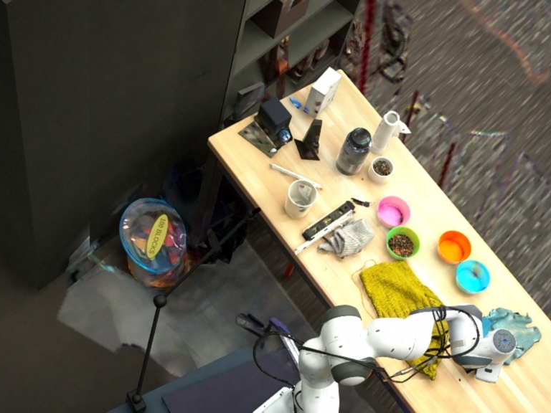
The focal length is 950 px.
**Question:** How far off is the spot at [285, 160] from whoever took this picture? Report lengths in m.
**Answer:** ~3.33 meters

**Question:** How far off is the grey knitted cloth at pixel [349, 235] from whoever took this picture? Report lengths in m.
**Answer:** ~3.18 meters

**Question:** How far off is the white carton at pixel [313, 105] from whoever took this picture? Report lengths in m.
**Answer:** ~3.36 meters

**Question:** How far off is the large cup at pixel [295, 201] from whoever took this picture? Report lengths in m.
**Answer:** ~3.25 meters

